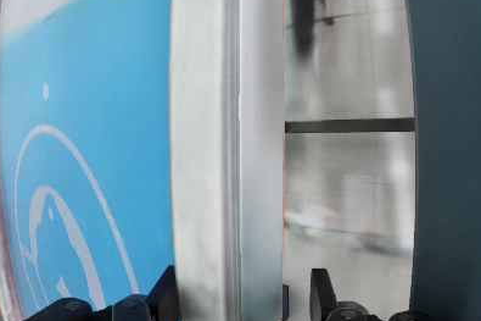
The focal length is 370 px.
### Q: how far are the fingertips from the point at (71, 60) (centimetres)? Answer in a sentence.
The gap between the jaw tips and the point at (71, 60) is about 19.2 cm.

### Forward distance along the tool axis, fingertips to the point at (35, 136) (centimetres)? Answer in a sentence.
Depth-wise, along the approach, the point at (35, 136) lies in front of the fingers by 13.0 cm.

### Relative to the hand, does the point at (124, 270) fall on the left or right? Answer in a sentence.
In the photo, the point at (124, 270) is found to the left of the gripper.

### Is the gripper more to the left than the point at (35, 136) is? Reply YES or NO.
NO

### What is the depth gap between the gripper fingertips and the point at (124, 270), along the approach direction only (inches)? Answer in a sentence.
Along the tool axis, the point at (124, 270) sits beyond the tool tip by 1.9 in.

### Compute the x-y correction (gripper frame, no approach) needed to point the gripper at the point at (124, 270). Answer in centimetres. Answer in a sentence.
To line the gripper up with the point at (124, 270) in its own frame, it should move 7.9 cm left and 2.1 cm down.

